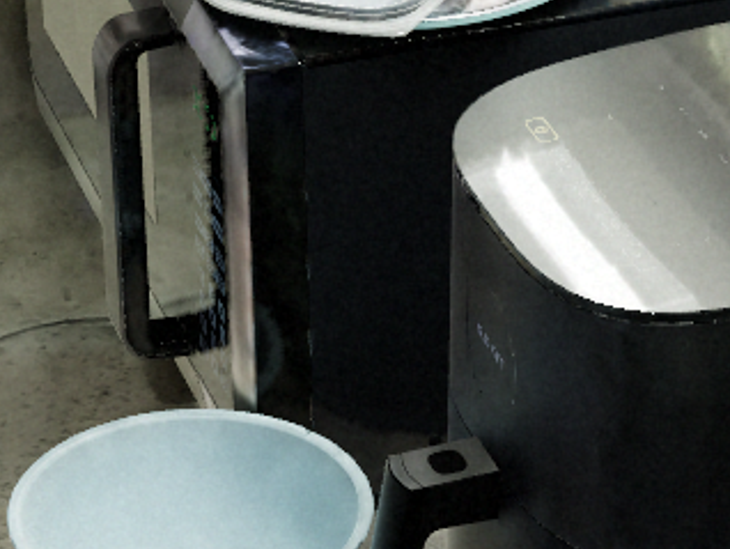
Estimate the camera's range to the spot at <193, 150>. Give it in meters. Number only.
2.39
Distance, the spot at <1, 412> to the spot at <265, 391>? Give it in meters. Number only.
0.21
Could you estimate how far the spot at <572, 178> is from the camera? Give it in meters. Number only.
2.17
